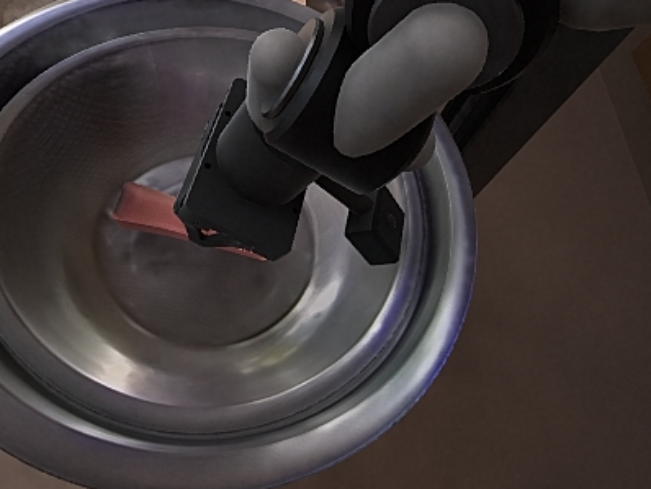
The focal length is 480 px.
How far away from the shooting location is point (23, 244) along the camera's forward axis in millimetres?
308

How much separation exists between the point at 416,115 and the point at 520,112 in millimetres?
638

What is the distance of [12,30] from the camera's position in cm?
32.1

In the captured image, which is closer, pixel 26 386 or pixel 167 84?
pixel 26 386

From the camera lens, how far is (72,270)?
339 mm

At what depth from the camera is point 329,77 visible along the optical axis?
0.16 metres

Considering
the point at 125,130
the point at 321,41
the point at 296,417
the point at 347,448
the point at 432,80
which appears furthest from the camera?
the point at 125,130

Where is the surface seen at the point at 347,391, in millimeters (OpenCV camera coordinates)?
(13, 91, 296)

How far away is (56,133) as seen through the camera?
0.35 meters

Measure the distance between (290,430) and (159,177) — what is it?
0.819ft

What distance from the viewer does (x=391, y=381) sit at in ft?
0.91

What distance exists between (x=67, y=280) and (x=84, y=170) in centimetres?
9.3

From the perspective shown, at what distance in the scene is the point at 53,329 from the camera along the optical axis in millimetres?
283

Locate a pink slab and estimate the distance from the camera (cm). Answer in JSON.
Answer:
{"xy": [138, 215], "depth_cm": 36.0}

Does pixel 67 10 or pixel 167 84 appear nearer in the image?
pixel 67 10

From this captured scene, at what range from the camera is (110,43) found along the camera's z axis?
0.36 meters

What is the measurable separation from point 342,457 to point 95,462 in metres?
0.12

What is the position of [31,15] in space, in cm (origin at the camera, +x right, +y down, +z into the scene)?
(-20.5, -15.8, 32.9)
